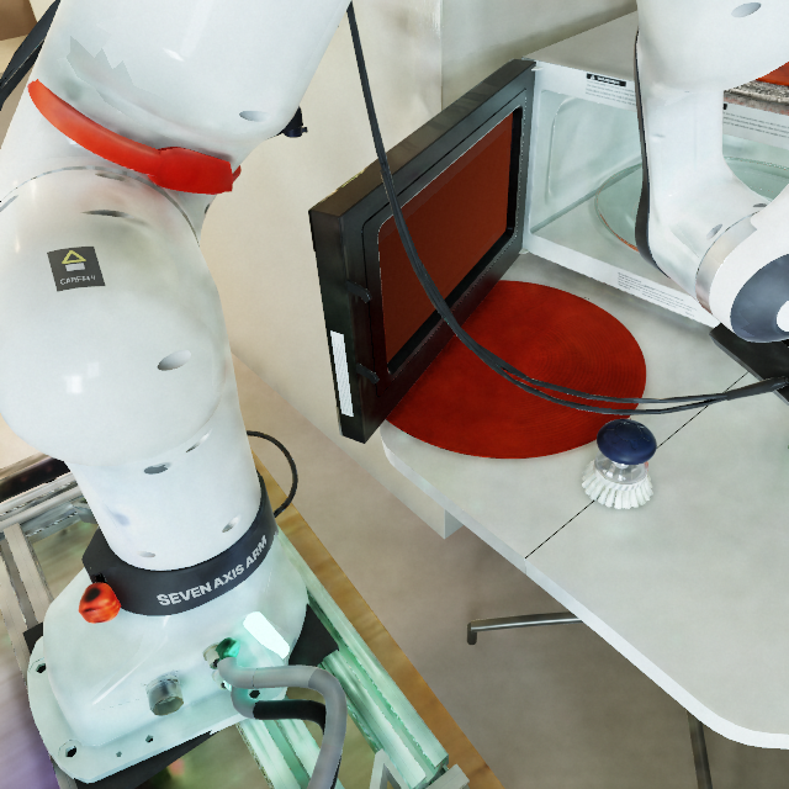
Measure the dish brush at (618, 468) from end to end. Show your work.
Actual span ≈ 9.3 cm
Edges: (615, 507), (622, 419)
Span in pixels = √((622 - 615)² + (507 - 419)²) = 88 px
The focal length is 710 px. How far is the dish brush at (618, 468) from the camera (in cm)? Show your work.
Distance = focal length · actual span / span in pixels = 710 · 9.3 / 88 = 75.0 cm
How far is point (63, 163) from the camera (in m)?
0.35
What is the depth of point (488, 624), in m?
1.33
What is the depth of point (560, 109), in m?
1.01
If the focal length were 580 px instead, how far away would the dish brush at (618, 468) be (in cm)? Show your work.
Distance = focal length · actual span / span in pixels = 580 · 9.3 / 88 = 61.3 cm
